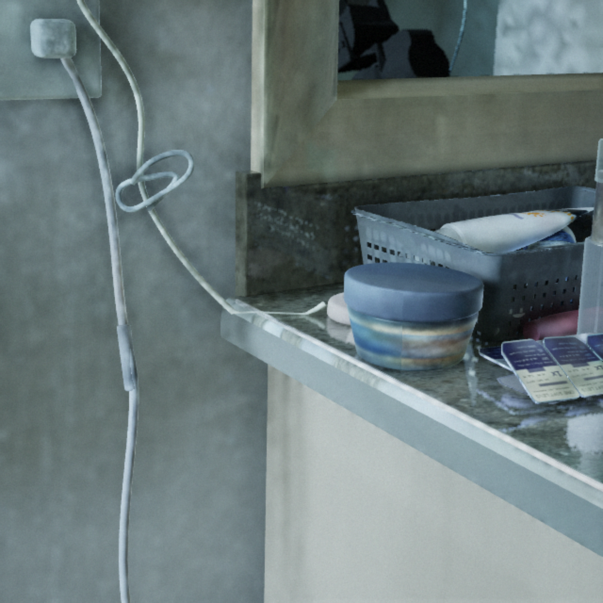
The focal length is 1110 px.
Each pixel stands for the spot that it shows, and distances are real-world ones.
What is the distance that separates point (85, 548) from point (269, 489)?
14.2 centimetres

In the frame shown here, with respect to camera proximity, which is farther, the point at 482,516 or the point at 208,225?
the point at 208,225

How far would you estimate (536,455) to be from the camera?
0.513 m

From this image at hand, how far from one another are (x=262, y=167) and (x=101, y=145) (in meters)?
0.120

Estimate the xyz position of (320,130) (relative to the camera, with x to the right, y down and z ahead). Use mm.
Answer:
(13, -117, 757)

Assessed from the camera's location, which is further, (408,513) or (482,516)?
(408,513)

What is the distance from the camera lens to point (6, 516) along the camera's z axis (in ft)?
2.374

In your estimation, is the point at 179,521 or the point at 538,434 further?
the point at 179,521

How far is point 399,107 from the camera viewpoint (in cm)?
78.7

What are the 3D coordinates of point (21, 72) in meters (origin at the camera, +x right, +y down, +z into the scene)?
(-0.164, -0.135, 0.651)

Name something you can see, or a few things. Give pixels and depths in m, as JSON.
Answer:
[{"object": "blue cream jar", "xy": [388, 301], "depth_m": 0.608}]

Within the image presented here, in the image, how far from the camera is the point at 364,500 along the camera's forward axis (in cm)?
71.1

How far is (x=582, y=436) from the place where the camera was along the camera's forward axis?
0.539m

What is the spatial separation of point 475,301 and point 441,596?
17.6 centimetres

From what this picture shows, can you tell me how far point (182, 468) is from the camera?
78.5 cm

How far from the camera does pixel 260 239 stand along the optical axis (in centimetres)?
75.6

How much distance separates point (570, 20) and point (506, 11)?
0.067m

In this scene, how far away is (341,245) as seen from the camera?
793mm
